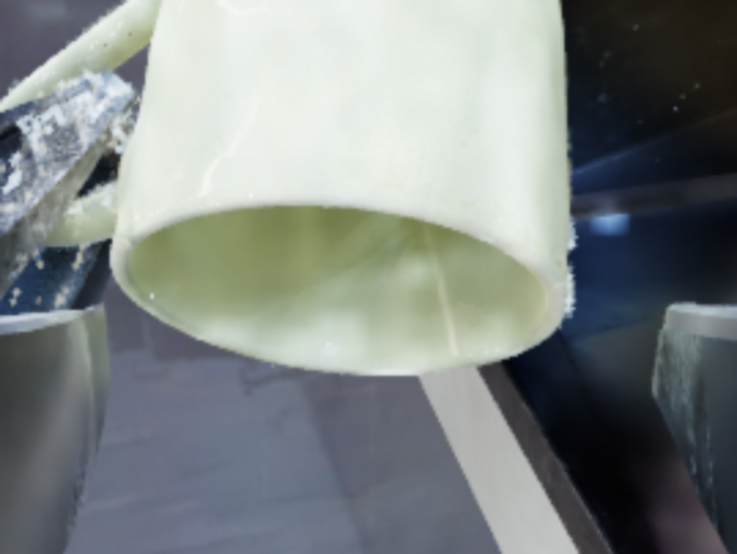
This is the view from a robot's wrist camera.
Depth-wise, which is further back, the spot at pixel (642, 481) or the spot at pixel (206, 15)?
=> The spot at pixel (642, 481).
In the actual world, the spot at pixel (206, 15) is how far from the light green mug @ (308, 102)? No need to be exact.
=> Around 3 cm.
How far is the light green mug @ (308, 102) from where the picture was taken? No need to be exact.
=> Around 16 cm.
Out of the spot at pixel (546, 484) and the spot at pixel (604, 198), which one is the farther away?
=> The spot at pixel (604, 198).
